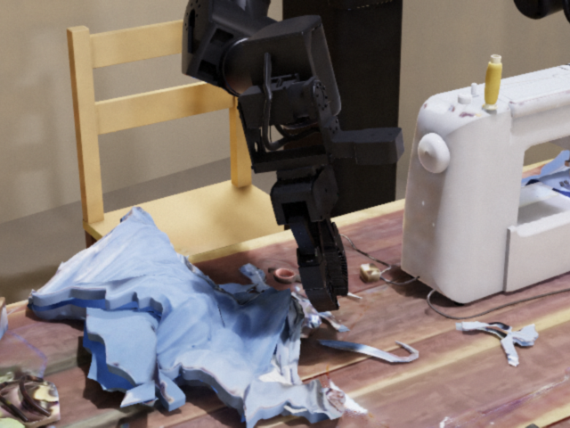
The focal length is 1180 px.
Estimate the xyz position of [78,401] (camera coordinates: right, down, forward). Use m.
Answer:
(-0.236, 0.214, 1.351)

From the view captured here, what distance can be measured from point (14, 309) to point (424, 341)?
535 millimetres

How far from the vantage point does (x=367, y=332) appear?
1.49 metres

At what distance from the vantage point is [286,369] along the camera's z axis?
4.562 ft

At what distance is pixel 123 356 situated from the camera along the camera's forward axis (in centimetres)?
133.6

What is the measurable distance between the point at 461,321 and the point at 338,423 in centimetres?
28.0

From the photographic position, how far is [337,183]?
2064 millimetres

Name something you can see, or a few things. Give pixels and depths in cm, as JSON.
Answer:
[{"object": "denim scrap", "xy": [513, 337], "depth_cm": 145.5}, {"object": "crumpled blue jeans", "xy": [175, 334], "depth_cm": 139.0}, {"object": "white sewing machine", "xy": [480, 156], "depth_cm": 146.5}, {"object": "thin denim strip", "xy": [368, 351], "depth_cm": 143.3}]

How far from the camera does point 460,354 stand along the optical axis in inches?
56.64

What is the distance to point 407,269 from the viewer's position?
159.0 centimetres

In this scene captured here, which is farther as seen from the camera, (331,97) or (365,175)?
(365,175)

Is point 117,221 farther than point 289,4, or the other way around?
point 117,221

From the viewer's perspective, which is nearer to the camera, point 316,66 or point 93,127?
point 316,66

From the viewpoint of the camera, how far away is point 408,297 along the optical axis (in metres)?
1.57

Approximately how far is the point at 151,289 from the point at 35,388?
0.606 ft

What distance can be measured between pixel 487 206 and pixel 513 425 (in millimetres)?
315

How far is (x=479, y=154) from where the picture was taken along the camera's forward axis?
146.3 cm

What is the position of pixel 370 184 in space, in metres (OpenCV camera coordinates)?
(0.153, -0.053, 2.109)
